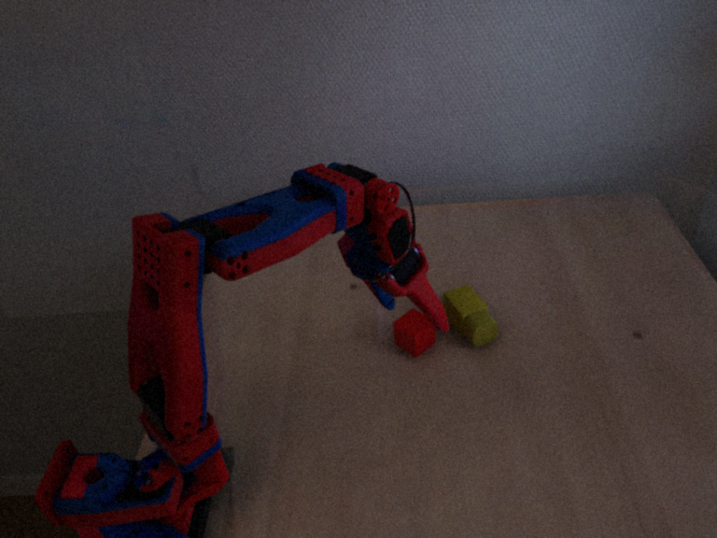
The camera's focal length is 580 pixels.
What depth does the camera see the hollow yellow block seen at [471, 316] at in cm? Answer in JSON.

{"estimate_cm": 58.5}

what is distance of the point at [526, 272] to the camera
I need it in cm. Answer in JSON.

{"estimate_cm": 67.8}

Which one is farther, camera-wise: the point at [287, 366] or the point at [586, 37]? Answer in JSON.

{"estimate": "point at [586, 37]"}

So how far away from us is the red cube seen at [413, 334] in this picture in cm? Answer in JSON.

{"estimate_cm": 57.2}

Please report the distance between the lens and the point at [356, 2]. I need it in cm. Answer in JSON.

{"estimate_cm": 70.2}

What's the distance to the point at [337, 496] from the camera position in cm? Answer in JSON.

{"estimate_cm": 47.7}

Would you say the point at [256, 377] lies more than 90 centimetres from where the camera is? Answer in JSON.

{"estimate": false}

